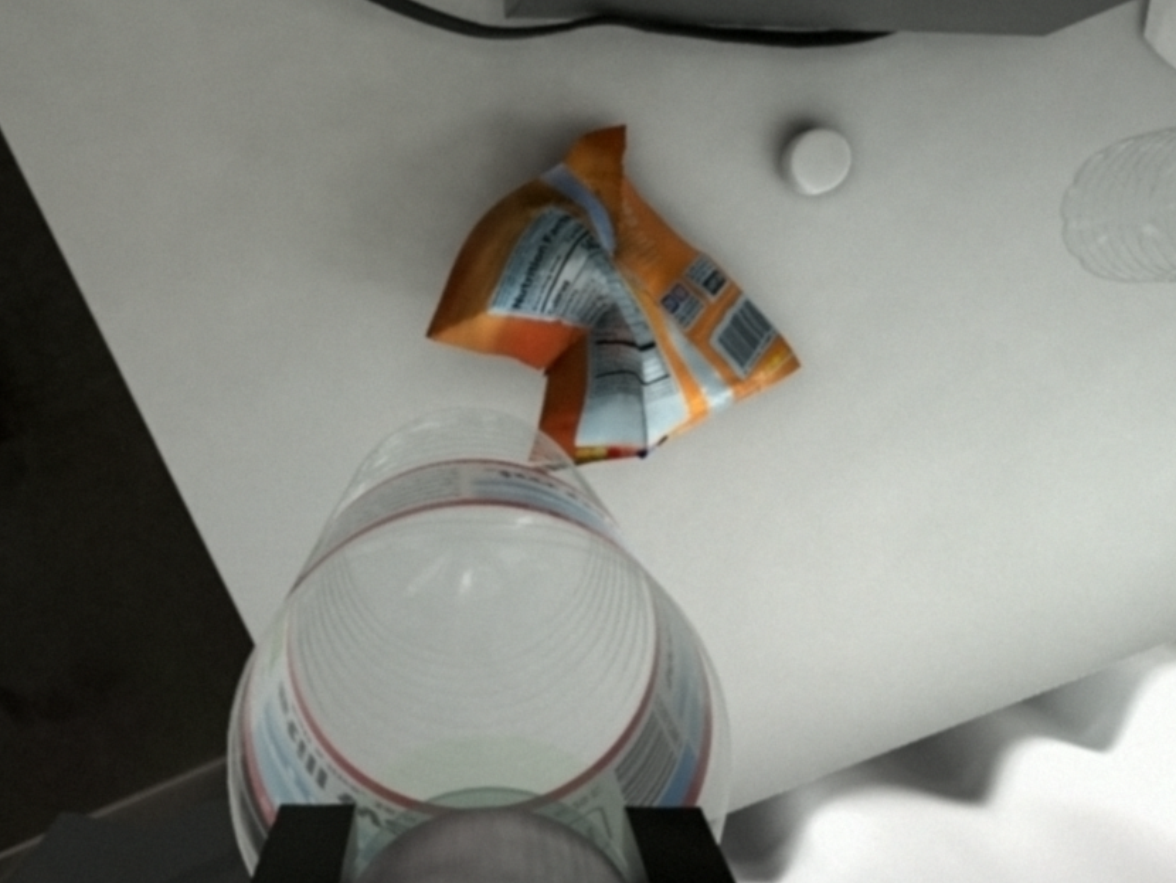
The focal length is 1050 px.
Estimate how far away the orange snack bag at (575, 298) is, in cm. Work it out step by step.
True span ≈ 12.1 cm
Endpoints: (501, 198), (677, 434)
Apparent span = √((677 − 501)² + (434 − 198)²) = 294 px
Distance from the camera = focal length × true span ÷ apparent span = 1050 × 12.1 ÷ 294 = 43.2 cm
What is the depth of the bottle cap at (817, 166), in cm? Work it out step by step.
True span ≈ 2.7 cm
Endpoints: (806, 131), (826, 191)
Apparent span = √((826 − 806)² + (191 − 131)²) = 63 px
Distance from the camera = focal length × true span ÷ apparent span = 1050 × 2.7 ÷ 63 = 45.0 cm
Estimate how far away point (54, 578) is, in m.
1.265
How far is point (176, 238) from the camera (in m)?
0.468
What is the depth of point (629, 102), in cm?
46.0
